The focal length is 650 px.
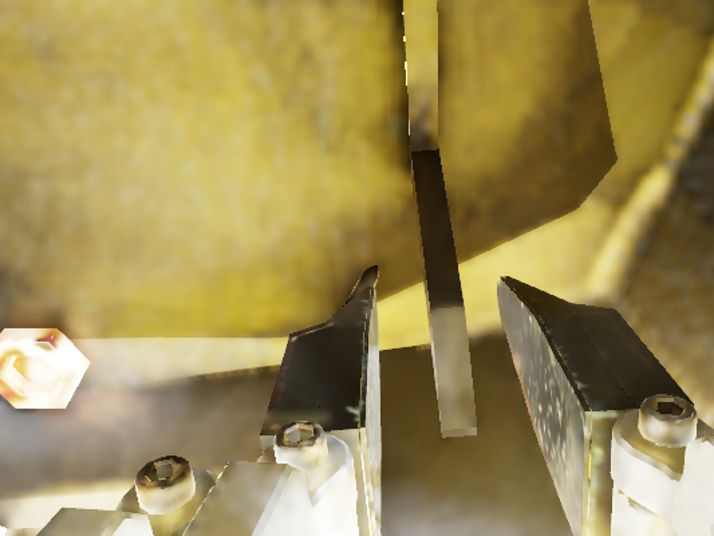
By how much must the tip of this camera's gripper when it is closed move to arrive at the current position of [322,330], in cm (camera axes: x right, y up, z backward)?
(-2.1, -0.4, 3.3)

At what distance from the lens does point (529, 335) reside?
0.327ft

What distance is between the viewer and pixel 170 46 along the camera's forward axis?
0.129 meters

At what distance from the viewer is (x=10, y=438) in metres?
0.189

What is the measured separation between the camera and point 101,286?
0.555 ft

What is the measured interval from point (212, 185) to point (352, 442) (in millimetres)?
92

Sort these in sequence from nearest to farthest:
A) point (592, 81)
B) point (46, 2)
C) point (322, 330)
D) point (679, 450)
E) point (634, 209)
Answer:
point (679, 450)
point (322, 330)
point (46, 2)
point (592, 81)
point (634, 209)

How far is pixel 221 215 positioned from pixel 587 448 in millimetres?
107

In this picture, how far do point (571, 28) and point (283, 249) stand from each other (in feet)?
0.273

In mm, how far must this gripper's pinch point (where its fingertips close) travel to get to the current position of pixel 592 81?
61

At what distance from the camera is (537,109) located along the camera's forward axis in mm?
147

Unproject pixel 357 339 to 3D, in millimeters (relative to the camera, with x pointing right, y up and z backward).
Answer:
(0, -10, -94)

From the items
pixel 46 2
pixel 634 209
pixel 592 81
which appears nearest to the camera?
pixel 46 2

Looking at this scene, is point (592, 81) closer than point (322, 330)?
No

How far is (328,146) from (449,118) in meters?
0.028

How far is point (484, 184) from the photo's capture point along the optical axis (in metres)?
0.159

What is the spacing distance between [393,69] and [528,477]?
9.9 centimetres

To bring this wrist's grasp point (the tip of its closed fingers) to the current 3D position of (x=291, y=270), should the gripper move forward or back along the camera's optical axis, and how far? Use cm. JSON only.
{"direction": "forward", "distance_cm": 3.7}

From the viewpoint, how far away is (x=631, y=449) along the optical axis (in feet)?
0.205

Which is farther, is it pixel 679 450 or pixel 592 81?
pixel 592 81

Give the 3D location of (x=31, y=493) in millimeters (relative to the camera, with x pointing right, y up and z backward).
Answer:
(-89, -62, -182)

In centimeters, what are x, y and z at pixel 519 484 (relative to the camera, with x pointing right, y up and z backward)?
(3.9, -5.1, -15.4)

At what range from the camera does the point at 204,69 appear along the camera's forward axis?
0.133 metres

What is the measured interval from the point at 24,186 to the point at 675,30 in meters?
0.148

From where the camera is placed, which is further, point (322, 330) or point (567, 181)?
point (567, 181)

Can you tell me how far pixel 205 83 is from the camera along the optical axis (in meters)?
0.135

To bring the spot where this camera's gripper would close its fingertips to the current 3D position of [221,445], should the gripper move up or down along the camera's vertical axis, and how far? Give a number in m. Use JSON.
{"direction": "down", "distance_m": 0.043}
